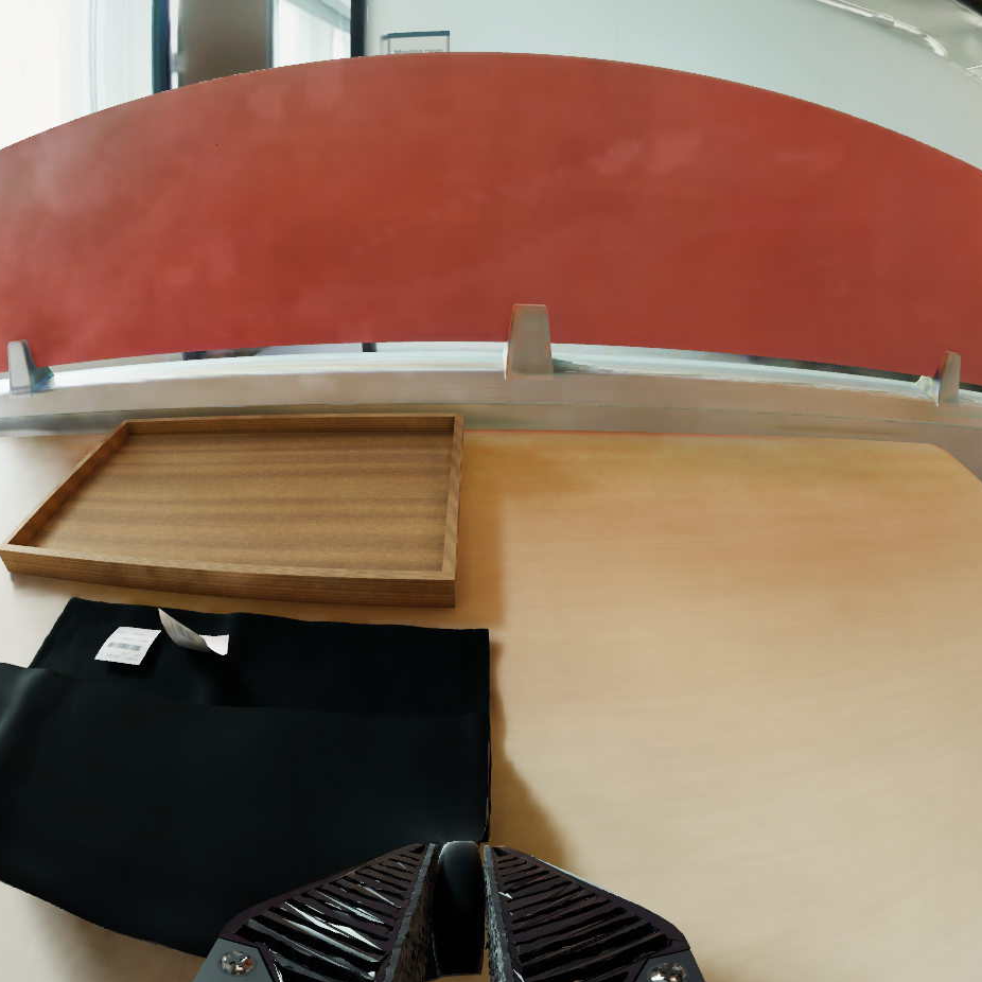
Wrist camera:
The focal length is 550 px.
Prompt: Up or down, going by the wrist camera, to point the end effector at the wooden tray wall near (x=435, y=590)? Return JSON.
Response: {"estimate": "up"}

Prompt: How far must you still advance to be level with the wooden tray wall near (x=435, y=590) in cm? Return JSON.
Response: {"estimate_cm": 24}

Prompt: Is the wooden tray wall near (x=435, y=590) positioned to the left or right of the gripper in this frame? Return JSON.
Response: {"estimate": "left"}

